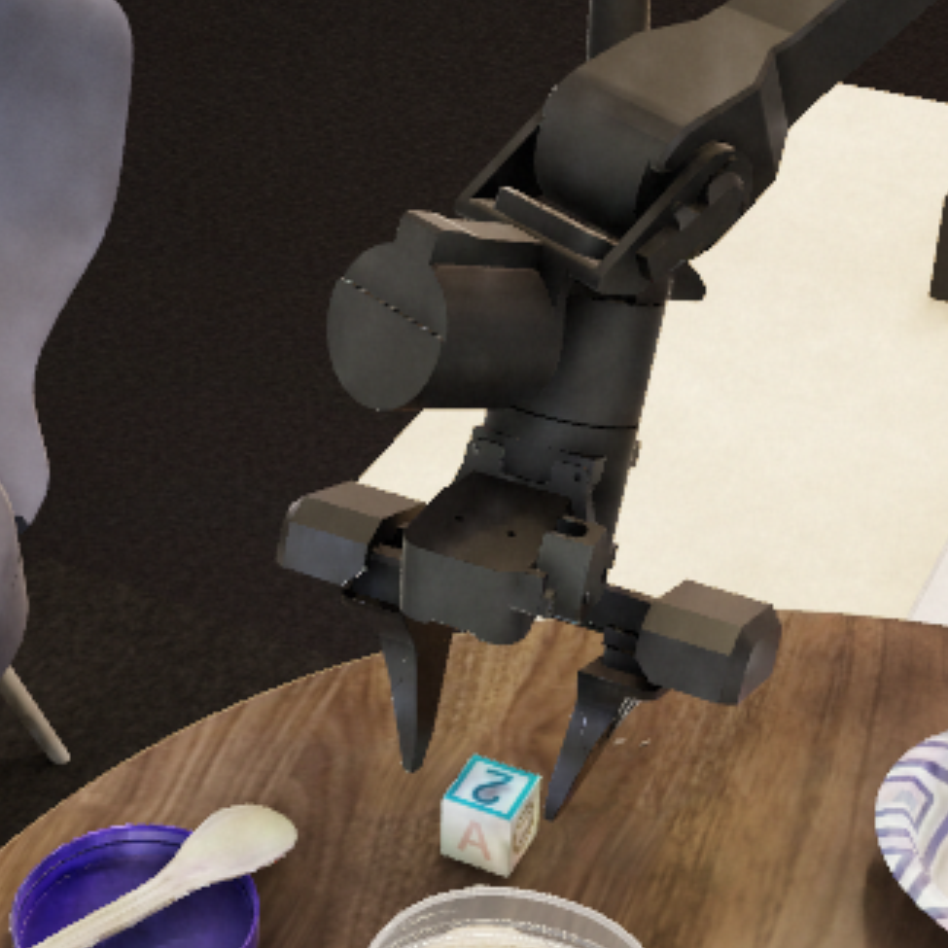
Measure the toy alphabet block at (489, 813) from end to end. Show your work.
Physical size ≈ 4.2 cm
Endpoints: (472, 866), (506, 764)
Size in the image = √((506 - 472)² + (866 - 764)²) = 108 px
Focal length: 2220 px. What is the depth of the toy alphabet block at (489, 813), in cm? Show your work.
Distance = focal length · physical size / size in the image = 2220 · 4.2 / 108 = 86.3 cm
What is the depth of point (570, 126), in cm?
78.6
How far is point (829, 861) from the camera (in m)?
0.874
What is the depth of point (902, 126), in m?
1.981
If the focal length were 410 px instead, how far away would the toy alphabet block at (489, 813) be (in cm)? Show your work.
Distance = focal length · physical size / size in the image = 410 · 4.2 / 108 = 15.9 cm
